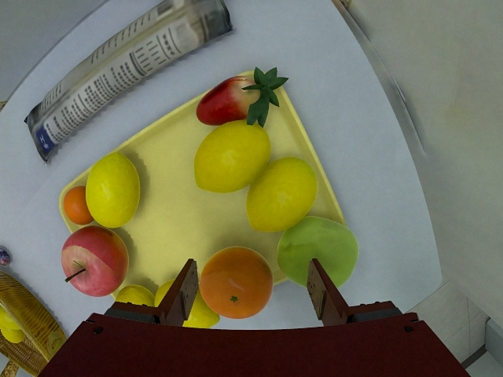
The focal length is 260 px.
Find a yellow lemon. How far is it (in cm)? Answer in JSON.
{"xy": [295, 176], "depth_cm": 21.1}
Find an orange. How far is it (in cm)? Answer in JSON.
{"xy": [246, 290], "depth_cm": 22.2}
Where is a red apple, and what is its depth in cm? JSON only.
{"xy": [103, 250], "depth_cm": 22.8}
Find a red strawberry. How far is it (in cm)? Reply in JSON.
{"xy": [214, 111], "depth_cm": 21.7}
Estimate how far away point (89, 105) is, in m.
0.23
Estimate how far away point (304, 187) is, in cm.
21.1
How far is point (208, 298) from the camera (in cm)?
22.9
